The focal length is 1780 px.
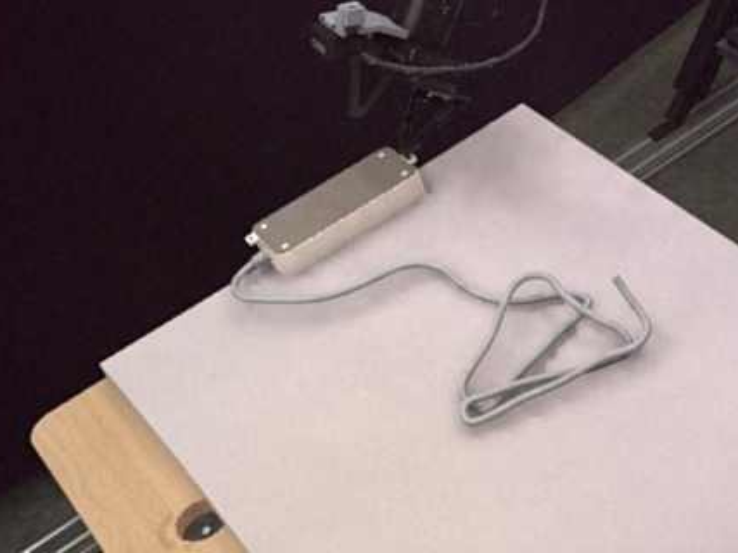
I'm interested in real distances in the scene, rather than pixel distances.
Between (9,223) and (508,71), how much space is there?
82.6cm

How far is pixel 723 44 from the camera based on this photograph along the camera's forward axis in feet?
5.837

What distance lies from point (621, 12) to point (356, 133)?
525 millimetres

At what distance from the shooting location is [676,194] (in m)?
2.667

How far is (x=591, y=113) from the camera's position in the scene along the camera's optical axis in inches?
113.84

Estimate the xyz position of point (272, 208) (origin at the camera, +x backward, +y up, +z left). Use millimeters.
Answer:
(-2645, 102, 144)

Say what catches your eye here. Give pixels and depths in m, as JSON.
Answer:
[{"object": "power strip", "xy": [337, 222], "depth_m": 1.719}, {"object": "grey power cord", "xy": [273, 299], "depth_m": 1.659}]

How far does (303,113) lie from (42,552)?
2.387 ft

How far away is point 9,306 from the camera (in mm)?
2494

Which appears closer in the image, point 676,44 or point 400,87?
point 400,87

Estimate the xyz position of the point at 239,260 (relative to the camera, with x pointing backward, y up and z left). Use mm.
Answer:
(-2650, 24, 193)

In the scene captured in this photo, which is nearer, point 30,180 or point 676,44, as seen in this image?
point 30,180

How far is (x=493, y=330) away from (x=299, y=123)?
1.124 metres

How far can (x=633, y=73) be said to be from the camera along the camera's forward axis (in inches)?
115.75

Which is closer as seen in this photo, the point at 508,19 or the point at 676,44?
the point at 508,19

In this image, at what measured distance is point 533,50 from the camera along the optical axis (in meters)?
2.796

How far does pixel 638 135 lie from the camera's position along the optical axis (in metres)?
2.807

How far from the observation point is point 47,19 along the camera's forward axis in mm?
2346
